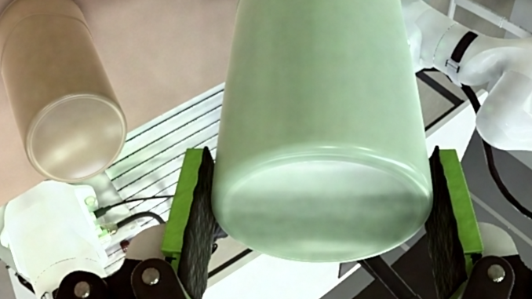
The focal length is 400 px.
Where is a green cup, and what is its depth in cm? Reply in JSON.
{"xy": [346, 192], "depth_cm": 10.8}
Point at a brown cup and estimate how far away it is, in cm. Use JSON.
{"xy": [38, 87], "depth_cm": 19.5}
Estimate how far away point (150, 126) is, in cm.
61.7
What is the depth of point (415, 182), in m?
0.103
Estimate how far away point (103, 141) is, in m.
0.226
